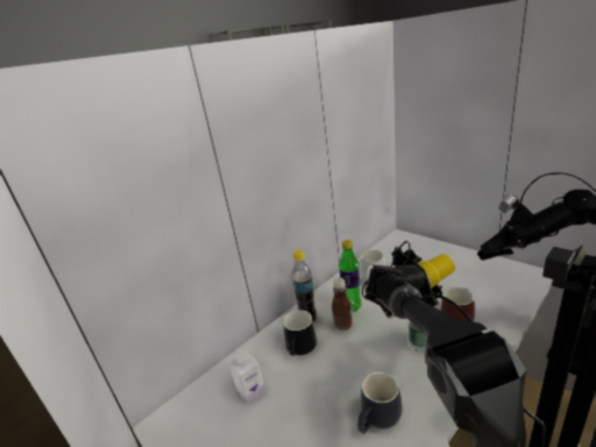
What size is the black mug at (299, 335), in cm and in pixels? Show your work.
Real size ≈ 12.1 cm
Edges: (297, 310), (302, 354)
Size in pixels = √((302 - 297)² + (354 - 310)²) = 44 px
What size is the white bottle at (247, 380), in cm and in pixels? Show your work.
Real size ≈ 13.5 cm
Edges: (239, 349), (253, 399)
Size in pixels = √((253 - 239)² + (399 - 349)²) = 52 px
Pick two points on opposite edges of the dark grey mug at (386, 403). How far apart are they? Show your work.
Real size ≈ 9.0 cm
Edges: (359, 403), (402, 403)
Size in pixels = 402 - 359 = 43 px
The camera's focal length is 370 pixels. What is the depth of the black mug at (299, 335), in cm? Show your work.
Depth = focal length × real size / size in pixels = 370 × 12.1 / 44 = 101.8 cm
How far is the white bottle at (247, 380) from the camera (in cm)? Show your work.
Depth = focal length × real size / size in pixels = 370 × 13.5 / 52 = 96.1 cm
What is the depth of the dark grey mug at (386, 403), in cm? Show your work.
Depth = focal length × real size / size in pixels = 370 × 9.0 / 43 = 77.4 cm
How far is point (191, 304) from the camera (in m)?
0.943
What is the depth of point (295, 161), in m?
1.090
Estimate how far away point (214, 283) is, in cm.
97.9
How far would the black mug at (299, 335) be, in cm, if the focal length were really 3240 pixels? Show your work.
Depth = focal length × real size / size in pixels = 3240 × 12.1 / 44 = 891.0 cm
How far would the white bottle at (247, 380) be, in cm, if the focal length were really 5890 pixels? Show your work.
Depth = focal length × real size / size in pixels = 5890 × 13.5 / 52 = 1529.1 cm
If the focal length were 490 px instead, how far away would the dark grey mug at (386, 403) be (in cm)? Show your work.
Depth = focal length × real size / size in pixels = 490 × 9.0 / 43 = 102.6 cm
